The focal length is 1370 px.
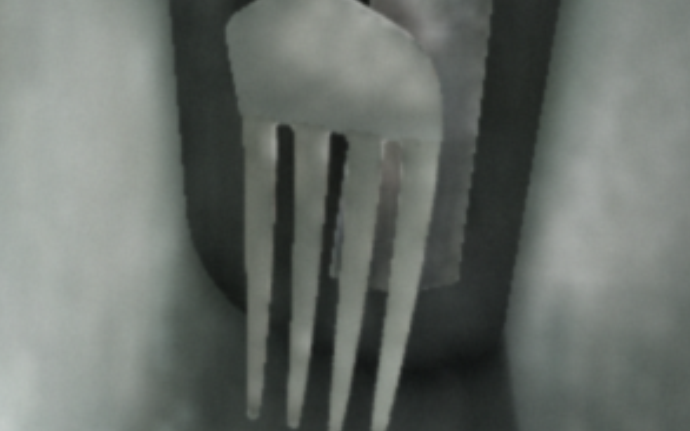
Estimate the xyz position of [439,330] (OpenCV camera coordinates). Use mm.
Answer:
(15, 19, 223)

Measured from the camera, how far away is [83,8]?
0.436 feet

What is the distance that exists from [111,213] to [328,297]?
7.0 cm

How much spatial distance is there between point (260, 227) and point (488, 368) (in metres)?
0.054

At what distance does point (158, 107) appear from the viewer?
0.578ft

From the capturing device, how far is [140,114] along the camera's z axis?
0.540 ft

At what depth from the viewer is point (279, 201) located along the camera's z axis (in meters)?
0.203

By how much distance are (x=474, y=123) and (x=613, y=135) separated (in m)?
0.033

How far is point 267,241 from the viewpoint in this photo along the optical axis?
19.1 centimetres

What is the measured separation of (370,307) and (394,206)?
0.099 ft

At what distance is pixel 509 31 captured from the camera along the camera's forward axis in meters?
0.180

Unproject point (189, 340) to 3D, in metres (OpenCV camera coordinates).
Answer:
(-0.023, 0.019, 0.203)

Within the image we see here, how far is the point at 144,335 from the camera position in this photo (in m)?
0.180

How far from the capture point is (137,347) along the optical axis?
17.6 cm
